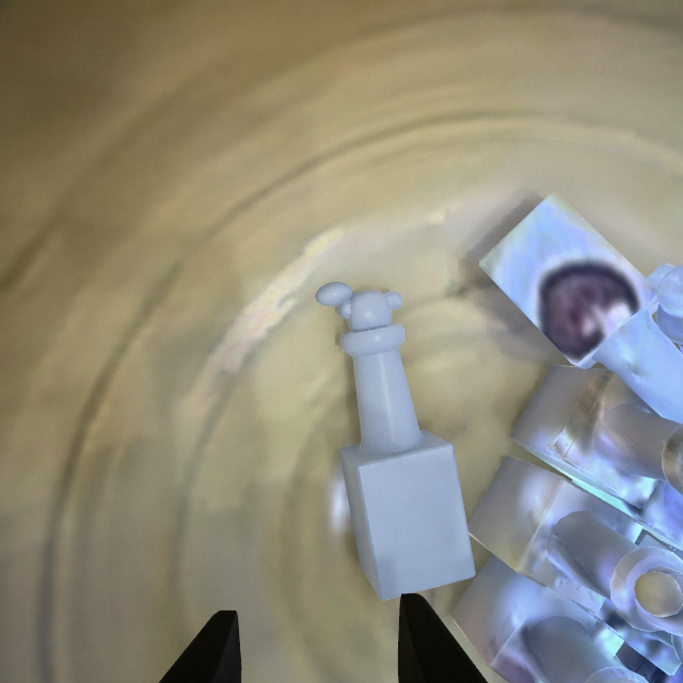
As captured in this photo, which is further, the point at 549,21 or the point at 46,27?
the point at 549,21

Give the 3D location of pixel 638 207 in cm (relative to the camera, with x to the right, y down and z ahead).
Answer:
(7.5, -3.4, 18.9)

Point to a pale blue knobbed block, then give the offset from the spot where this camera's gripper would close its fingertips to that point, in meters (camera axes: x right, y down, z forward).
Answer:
(560, 557), offset (0.052, 0.005, 0.054)

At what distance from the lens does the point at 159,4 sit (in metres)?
0.110

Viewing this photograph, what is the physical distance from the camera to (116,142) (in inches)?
5.02

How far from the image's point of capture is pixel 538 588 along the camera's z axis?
17.1 cm

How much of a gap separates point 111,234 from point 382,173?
0.065 meters

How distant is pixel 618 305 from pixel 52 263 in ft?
0.379

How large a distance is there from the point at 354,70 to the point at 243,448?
0.299ft

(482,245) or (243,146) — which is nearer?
(243,146)

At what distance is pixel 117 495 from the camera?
0.163 meters

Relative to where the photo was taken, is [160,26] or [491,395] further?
[491,395]

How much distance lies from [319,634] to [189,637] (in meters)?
0.036

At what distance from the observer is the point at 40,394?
14.1cm

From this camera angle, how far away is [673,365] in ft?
0.534

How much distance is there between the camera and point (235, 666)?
10.6 centimetres

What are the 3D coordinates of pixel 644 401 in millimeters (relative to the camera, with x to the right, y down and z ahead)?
(70, 14, 172)

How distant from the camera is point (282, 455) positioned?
189mm
